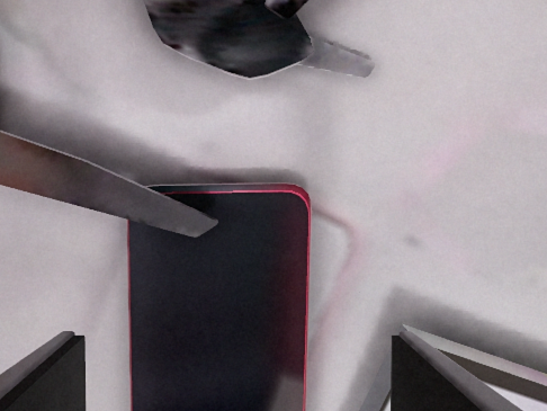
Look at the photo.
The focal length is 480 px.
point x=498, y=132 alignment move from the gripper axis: right: 111 millimetres, up: 81 millimetres
